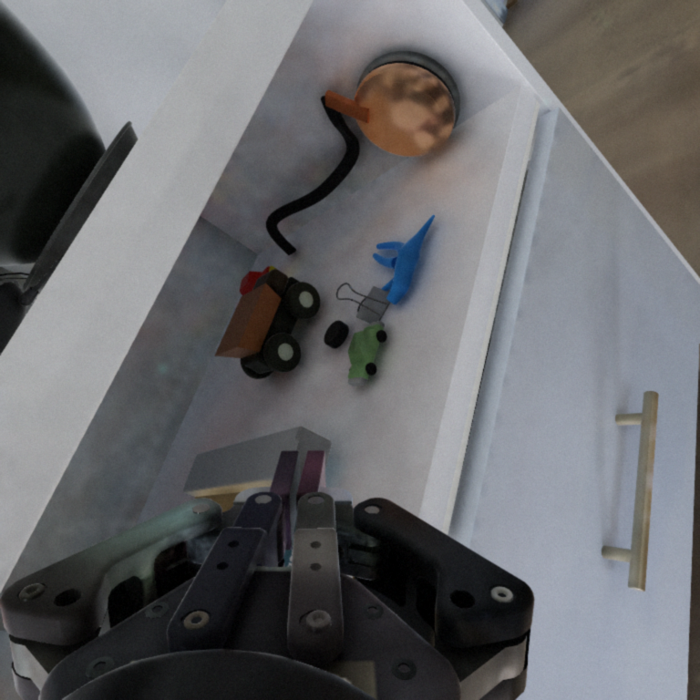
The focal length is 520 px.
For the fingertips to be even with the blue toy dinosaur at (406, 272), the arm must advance 18.5 centimetres.
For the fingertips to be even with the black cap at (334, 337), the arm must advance 21.3 centimetres.
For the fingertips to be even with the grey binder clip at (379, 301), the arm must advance 19.9 centimetres.
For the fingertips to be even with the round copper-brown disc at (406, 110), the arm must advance 25.7 centimetres.
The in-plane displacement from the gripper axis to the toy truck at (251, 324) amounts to 6.6 centimetres left and 1.6 centimetres up.
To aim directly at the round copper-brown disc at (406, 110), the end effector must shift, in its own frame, up.
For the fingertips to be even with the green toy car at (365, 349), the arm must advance 15.8 centimetres.
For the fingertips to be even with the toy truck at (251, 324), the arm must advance 24.4 centimetres.
